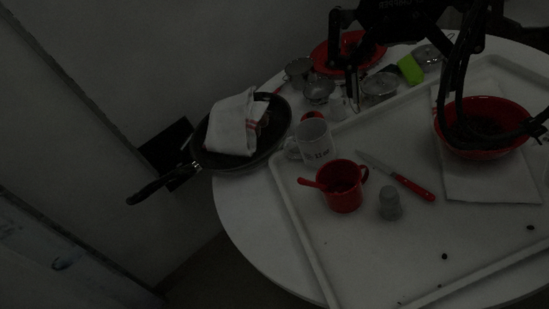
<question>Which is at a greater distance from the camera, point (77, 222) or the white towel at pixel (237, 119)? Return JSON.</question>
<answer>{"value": "point (77, 222)"}</answer>
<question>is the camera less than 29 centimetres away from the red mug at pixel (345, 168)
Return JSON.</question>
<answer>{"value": false}</answer>
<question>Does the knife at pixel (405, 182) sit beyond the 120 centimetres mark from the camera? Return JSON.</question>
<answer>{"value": false}</answer>
